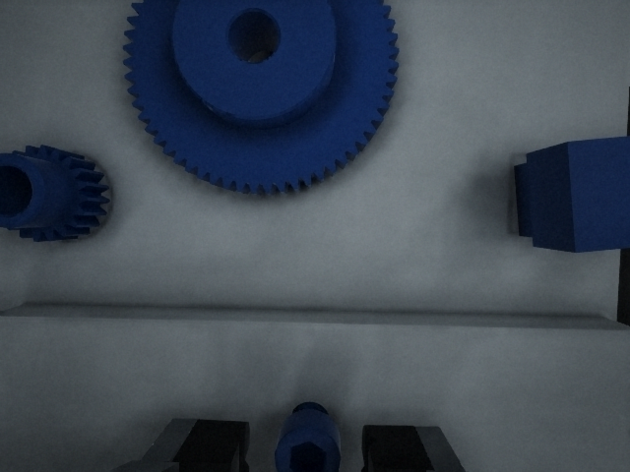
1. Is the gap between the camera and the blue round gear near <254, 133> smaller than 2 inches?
No.
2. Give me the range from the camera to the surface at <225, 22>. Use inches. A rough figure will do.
About 3 inches.
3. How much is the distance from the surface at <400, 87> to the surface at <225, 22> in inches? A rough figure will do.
About 2 inches.
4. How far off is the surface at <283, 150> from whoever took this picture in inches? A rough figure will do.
About 4 inches.
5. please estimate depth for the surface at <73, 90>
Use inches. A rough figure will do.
About 4 inches.
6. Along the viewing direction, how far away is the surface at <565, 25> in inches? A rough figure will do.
About 4 inches.
